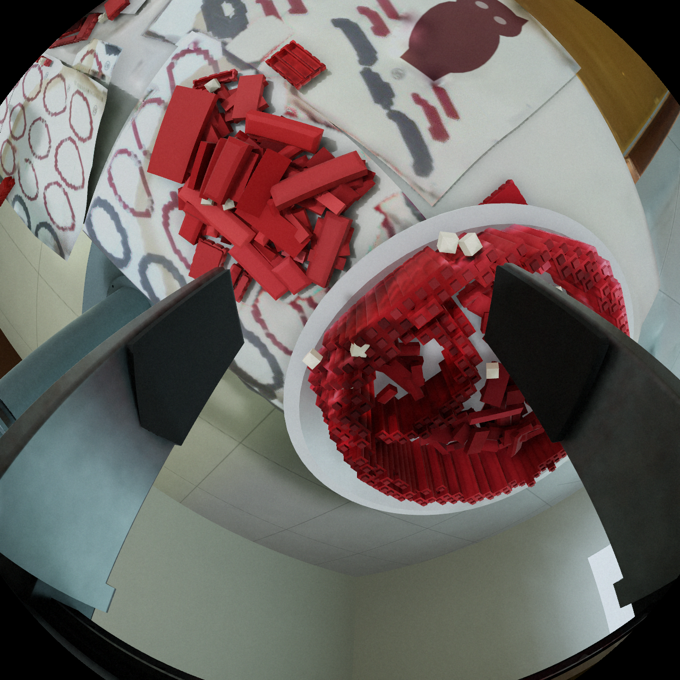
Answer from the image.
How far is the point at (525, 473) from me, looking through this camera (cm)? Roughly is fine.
21 centimeters
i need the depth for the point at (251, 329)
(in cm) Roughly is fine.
22 centimeters
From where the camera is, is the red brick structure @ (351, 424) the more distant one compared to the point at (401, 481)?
No
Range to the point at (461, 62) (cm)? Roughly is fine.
11 centimeters
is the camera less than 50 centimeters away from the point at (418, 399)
Yes
